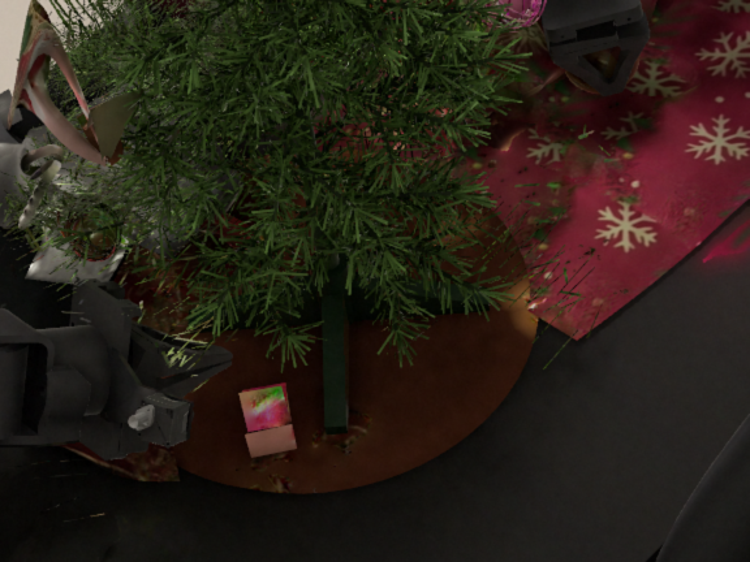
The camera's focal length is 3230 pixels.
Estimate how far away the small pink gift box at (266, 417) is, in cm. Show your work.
True size ≈ 4.4 cm
Edge pixels: (261, 386), (273, 453)
Size in the image = √((273 - 261)² + (453 - 386)²) = 68 px
Distance from the camera = focal length × true size / size in the image = 3230 × 4.4 / 68 = 209.0 cm
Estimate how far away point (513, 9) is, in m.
2.022
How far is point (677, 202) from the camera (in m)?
2.161
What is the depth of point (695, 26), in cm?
226.4
